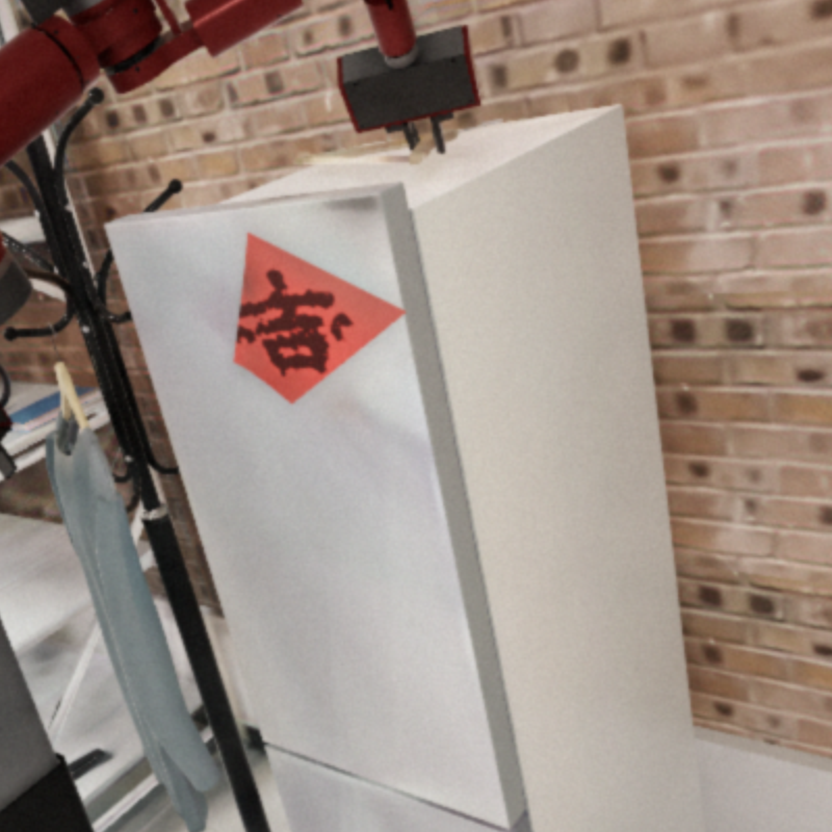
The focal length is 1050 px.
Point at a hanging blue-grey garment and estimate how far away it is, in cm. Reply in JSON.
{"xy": [182, 760], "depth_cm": 166.1}
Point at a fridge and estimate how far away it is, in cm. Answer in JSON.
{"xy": [410, 645], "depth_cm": 133.5}
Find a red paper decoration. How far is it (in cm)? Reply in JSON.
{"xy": [313, 310], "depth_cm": 118.3}
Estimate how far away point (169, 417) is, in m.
1.450
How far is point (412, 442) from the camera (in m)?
1.177
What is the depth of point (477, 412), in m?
1.225
